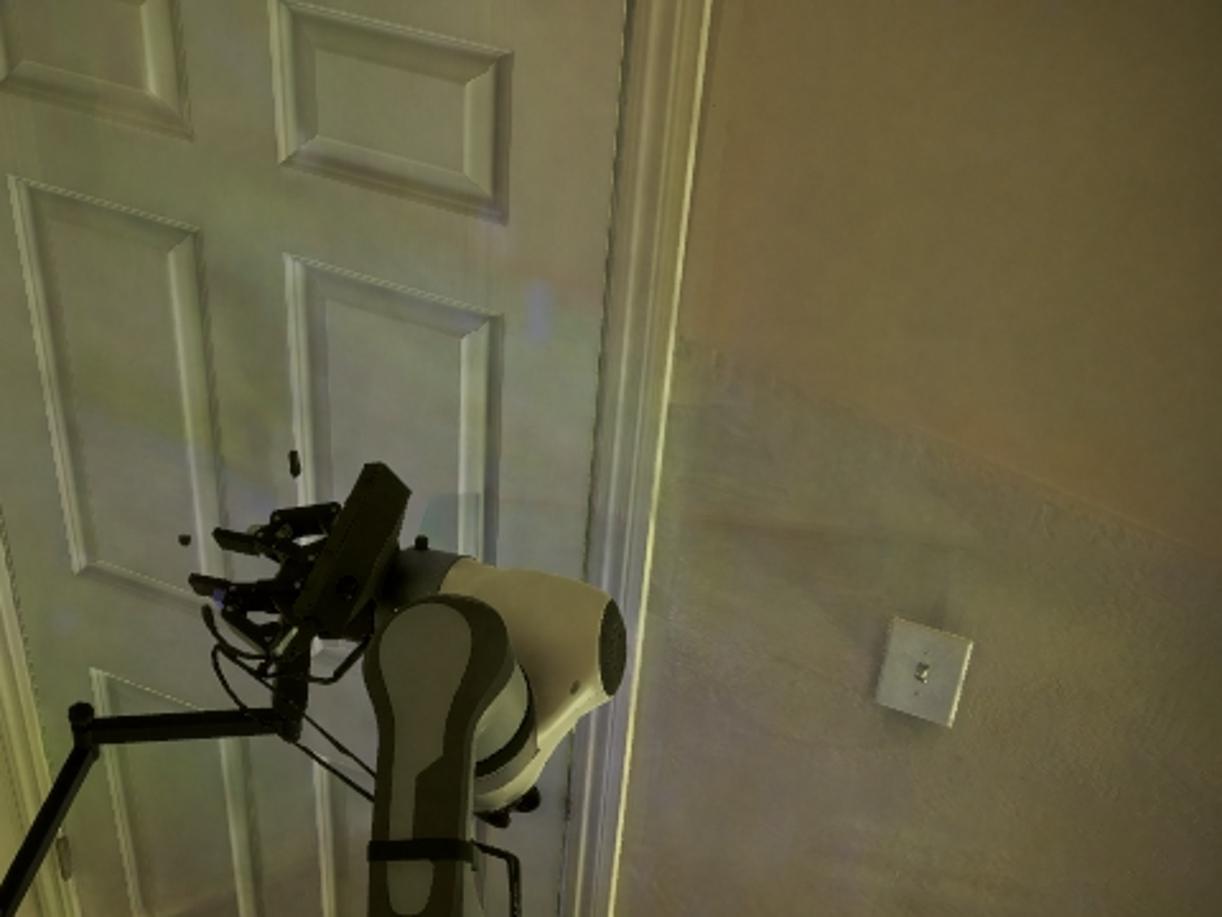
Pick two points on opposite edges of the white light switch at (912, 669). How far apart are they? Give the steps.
Real size ≈ 7.8 cm
Edge pixels: (883, 662), (962, 681)
Apparent size = √((962 - 883)² + (681 - 662)²) = 81 px
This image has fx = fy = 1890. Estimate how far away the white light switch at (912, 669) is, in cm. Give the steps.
Depth = focal length · real size / apparent size = 1890 · 7.8 / 81 = 182.0 cm
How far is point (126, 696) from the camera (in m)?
2.59
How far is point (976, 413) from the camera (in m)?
1.69
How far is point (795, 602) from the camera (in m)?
1.93
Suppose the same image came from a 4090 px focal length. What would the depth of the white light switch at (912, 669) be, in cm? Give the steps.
Depth = focal length · real size / apparent size = 4090 · 7.8 / 81 = 393.9 cm
